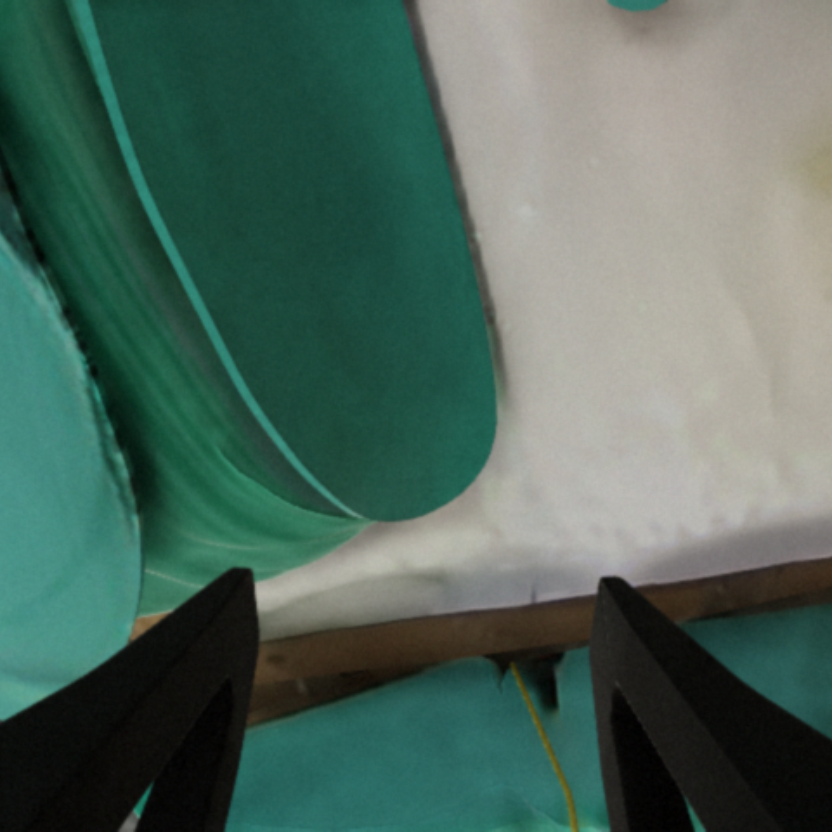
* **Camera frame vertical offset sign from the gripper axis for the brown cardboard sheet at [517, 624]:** down
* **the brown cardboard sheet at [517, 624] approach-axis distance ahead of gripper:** 9.2 centimetres
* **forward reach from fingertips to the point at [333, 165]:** 6.7 centimetres
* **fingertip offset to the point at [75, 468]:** left 6.0 centimetres; up 0.5 centimetres; forward 2.9 centimetres
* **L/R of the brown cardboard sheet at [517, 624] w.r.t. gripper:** right
